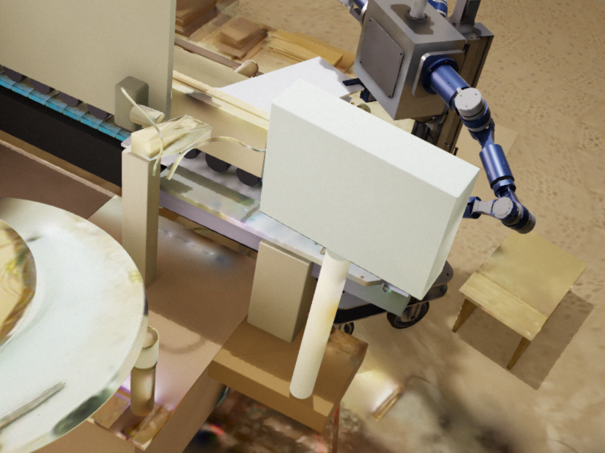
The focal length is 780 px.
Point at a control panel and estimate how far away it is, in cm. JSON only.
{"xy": [398, 183], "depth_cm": 157.6}
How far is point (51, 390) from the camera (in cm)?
164.2
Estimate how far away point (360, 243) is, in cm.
174.3
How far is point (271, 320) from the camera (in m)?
2.258
